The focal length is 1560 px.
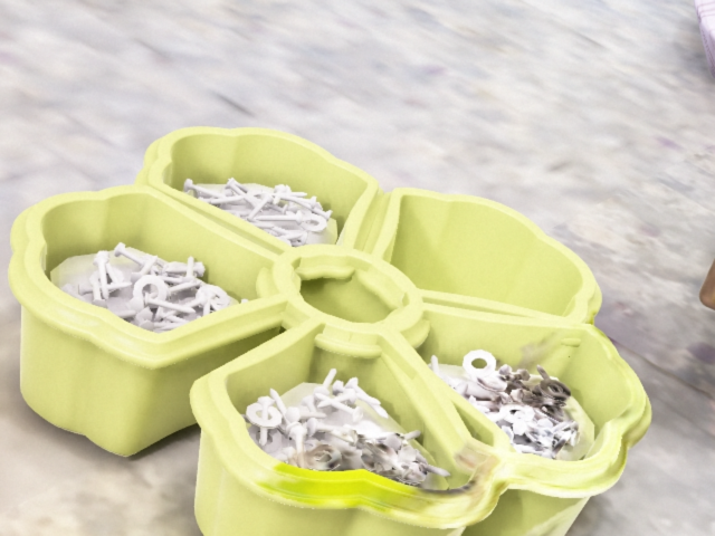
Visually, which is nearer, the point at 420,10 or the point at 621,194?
the point at 621,194

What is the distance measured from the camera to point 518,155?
823mm

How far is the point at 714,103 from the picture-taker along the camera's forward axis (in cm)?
96.7

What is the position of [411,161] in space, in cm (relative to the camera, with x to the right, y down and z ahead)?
(2.7, -5.4, 78.2)

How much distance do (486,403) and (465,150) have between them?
0.289m

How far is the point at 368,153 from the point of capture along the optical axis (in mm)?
776

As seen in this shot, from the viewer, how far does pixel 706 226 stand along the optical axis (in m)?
0.812

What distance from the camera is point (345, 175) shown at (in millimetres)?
629

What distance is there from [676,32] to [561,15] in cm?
8.9

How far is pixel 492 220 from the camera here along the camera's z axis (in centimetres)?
63.7

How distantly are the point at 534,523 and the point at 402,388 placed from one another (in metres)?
0.062

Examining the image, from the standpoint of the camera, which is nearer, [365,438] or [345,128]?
[365,438]

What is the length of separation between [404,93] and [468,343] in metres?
0.316

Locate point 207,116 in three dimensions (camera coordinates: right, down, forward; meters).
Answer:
(-0.074, -0.074, 0.763)

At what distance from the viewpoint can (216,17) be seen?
869mm

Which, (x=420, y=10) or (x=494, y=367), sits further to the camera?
(x=420, y=10)

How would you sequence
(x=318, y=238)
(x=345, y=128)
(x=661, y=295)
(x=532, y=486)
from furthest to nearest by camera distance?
(x=345, y=128), (x=661, y=295), (x=318, y=238), (x=532, y=486)

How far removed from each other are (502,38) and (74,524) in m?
0.548

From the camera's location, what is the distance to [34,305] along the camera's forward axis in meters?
0.498

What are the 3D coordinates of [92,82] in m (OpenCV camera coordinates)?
(-0.130, -0.091, 0.760)

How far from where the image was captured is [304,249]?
0.564m

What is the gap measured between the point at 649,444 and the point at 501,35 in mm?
406

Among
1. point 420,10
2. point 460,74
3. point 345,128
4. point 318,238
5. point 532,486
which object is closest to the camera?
point 532,486
